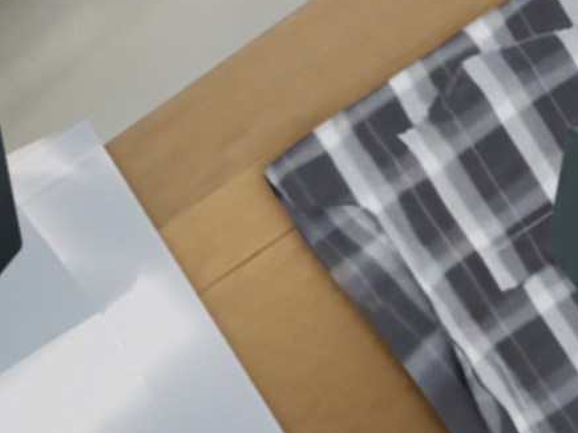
Distance of the spot at (541, 250) from the lens?
Options: 360 millimeters | 232 millimeters
360 millimeters
depth of the spot at (550, 300)
Options: 360 millimeters | 533 millimeters | 243 millimeters | 789 millimeters
360 millimeters
How far is the spot at (550, 300) to the spot at (500, 210)?
Options: 123 millimeters | 58 millimeters
58 millimeters
What's the depth to the spot at (514, 53)?
Options: 364 millimeters | 183 millimeters
364 millimeters
how far away is the spot at (541, 250) from the spot at (514, 53)
Options: 64 millimeters | 22 millimeters | 38 millimeters | 109 millimeters
109 millimeters
